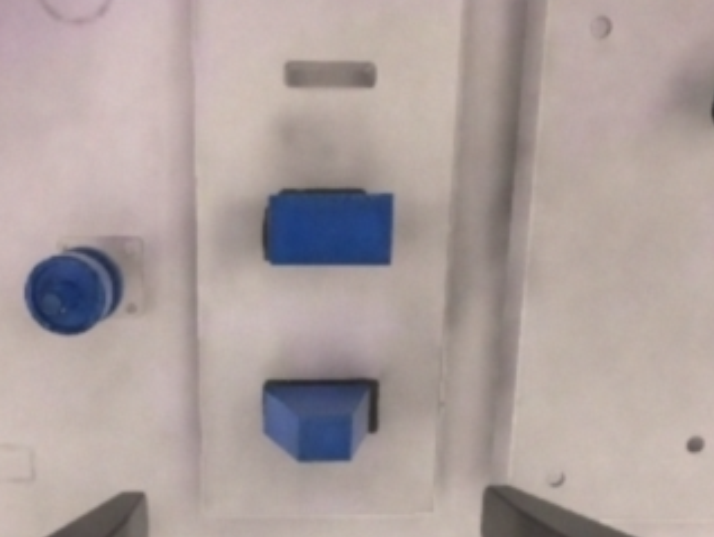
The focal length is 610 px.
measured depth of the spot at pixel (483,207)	5 in
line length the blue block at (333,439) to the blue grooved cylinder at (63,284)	2 in
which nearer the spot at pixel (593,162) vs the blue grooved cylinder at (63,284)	the blue grooved cylinder at (63,284)
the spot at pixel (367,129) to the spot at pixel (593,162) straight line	2 in
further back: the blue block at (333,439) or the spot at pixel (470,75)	the spot at pixel (470,75)
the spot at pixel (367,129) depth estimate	5 in
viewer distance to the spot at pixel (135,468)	5 in
